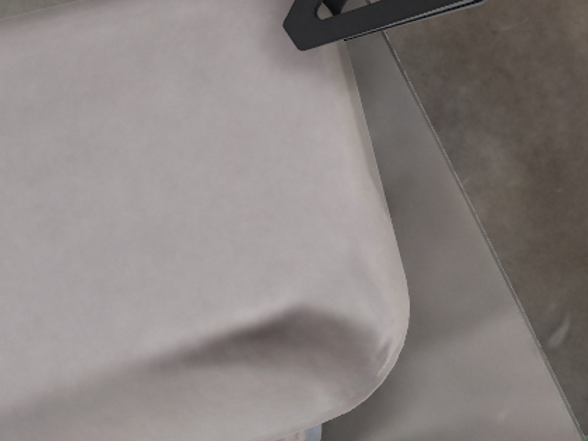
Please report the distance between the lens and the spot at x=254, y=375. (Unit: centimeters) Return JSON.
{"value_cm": 41.3}
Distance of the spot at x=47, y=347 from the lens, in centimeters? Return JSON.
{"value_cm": 40.7}
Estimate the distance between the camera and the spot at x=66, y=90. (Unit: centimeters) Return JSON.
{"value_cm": 42.5}
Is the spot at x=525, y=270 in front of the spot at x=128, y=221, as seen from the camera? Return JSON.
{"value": false}
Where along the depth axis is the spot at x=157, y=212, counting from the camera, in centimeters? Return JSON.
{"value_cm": 41.5}
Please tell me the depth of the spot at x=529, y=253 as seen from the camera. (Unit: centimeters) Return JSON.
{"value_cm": 133.3}
